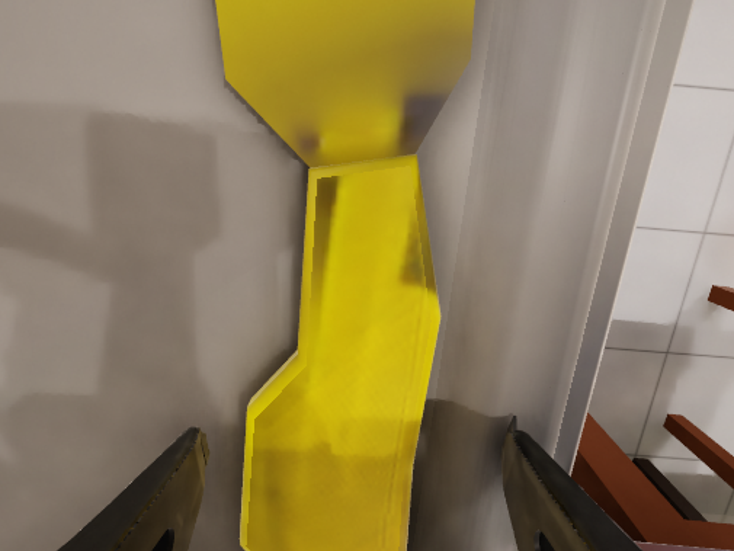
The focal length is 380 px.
Relative to the camera, point (531, 449) sits at a depth of 9 centimeters.
Relative to the camera, point (150, 111) sits at a depth of 8 centimeters.
Relative to the camera, point (271, 92) sits at a depth of 8 centimeters.
Relative to the camera, point (377, 69) sits at a depth of 8 centimeters.
Relative to the camera, point (401, 204) sits at a depth of 8 centimeters.
Relative to the camera, point (580, 182) sits at a depth of 8 centimeters.
Relative to the camera, point (80, 253) sits at a depth of 9 centimeters.
